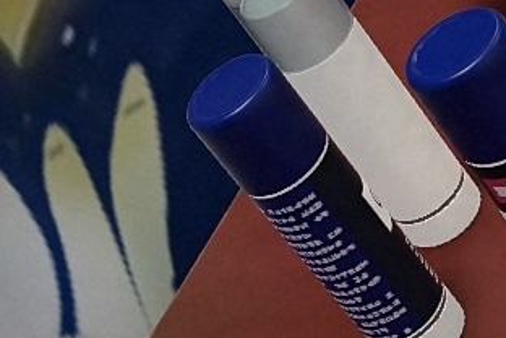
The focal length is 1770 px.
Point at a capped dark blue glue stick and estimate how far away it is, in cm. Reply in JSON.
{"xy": [331, 190], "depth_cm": 42.9}
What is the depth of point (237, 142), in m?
0.414
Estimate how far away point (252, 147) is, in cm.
41.5
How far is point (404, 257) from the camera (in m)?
0.448
